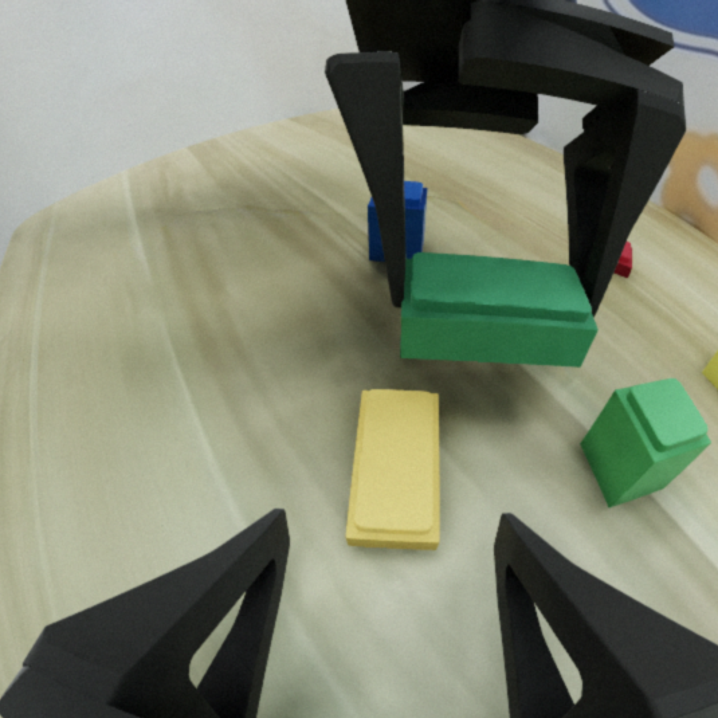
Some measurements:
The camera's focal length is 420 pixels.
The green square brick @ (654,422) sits 9.5 cm from the gripper's fingertips.
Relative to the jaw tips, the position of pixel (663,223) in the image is higher.
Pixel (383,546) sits 3.2 cm from the gripper's fingertips.
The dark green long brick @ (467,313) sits 6.8 cm from the gripper's fingertips.
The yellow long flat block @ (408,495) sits 2.8 cm from the gripper's fingertips.
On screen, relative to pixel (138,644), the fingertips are higher.
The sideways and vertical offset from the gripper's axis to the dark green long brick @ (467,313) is 2.2 cm to the right and 5.2 cm up.
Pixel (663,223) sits 37.4 cm from the gripper's fingertips.
